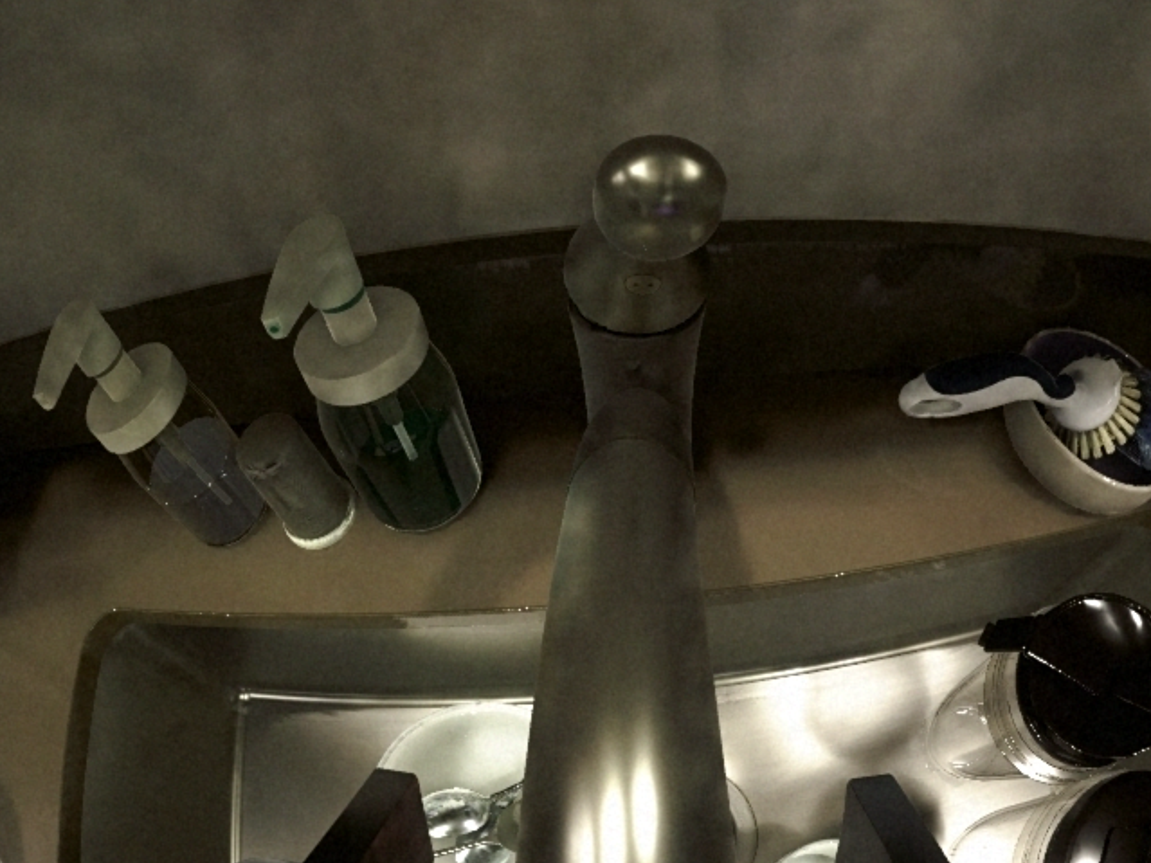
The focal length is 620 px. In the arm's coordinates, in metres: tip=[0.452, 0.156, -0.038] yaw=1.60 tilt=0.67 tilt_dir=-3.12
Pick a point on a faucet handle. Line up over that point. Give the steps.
Faucet handle: pixel (676, 181)
Going straight down, the gripper lands at: (633, 805)
Gap right in the picture: about 0.008 m
Gap up in the picture: about 0.092 m
Picture right, in the arm's axes = (cos(yaw), sin(yaw)) = (cos(1.60), sin(1.60)) = (-0.029, 1.000)
Picture up, in the arm's axes = (-sin(yaw), cos(yaw)) = (-1.000, -0.029)
Move = gap right * picture right + gap up * picture up = 0.008 * (-0.029, 1.000) + 0.092 * (-1.000, -0.029) = (-0.092, 0.005) m
New position = tip + move = (0.452, 0.156) + (-0.092, 0.005) = (0.360, 0.161) m
Distance to move = sqrt((-0.092)^2 + 0.005^2) = 0.092 m
Lined up before the move (within 0.02 m)? 0.092 >= 0.02, so no
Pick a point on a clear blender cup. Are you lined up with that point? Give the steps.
Clear blender cup: pixel (980, 735)
Going straight down, the gripper lands at: (633, 805)
Gap right in the picture: about 0.193 m
Gap up in the picture: about 0.030 m
Picture right, in the arm's axes = (cos(yaw), sin(yaw)) = (cos(1.60), sin(1.60)) = (-0.029, 1.000)
Picture up, in the arm's axes = (-sin(yaw), cos(yaw)) = (-1.000, -0.029)
Move = gap right * picture right + gap up * picture up = 0.193 * (-0.029, 1.000) + 0.030 * (-1.000, -0.029) = (-0.036, 0.192) m
New position = tip + move = (0.452, 0.156) + (-0.036, 0.192) = (0.416, 0.348) m
Distance to move = sqrt((-0.036)^2 + 0.192^2) = 0.195 m
Lined up (within 0.02 m)? 0.195 >= 0.02, so no
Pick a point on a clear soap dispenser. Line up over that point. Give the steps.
Clear soap dispenser: pixel (181, 483)
Going straight down, the gripper lands at: (633, 805)
Gap right in the picture: about -0.235 m
Gap up in the picture: about 0.121 m
Picture right, in the arm's axes = (cos(yaw), sin(yaw)) = (cos(1.60), sin(1.60)) = (-0.029, 1.000)
Picture up, in the arm's axes = (-sin(yaw), cos(yaw)) = (-1.000, -0.029)
Move = gap right * picture right + gap up * picture up = -0.235 * (-0.029, 1.000) + 0.121 * (-1.000, -0.029) = (-0.114, -0.239) m
New position = tip + move = (0.452, 0.156) + (-0.114, -0.239) = (0.338, -0.083) m
Distance to move = sqrt((-0.114)^2 + (-0.239)^2) = 0.265 m
Lined up before the move (within 0.02 m)? 0.265 >= 0.02, so no
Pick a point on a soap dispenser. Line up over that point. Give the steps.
Soap dispenser: pixel (402, 485)
Going straight down, the gripper lands at: (633, 805)
Gap right in the picture: about -0.113 m
Gap up in the picture: about 0.135 m
Picture right, in the arm's axes = (cos(yaw), sin(yaw)) = (cos(1.60), sin(1.60)) = (-0.029, 1.000)
Picture up, in the arm's axes = (-sin(yaw), cos(yaw)) = (-1.000, -0.029)
Move = gap right * picture right + gap up * picture up = -0.113 * (-0.029, 1.000) + 0.135 * (-1.000, -0.029) = (-0.132, -0.117) m
New position = tip + move = (0.452, 0.156) + (-0.132, -0.117) = (0.320, 0.039) m
Distance to move = sqrt((-0.132)^2 + (-0.117)^2) = 0.176 m
Lined up before the move (within 0.02 m)? 0.176 >= 0.02, so no
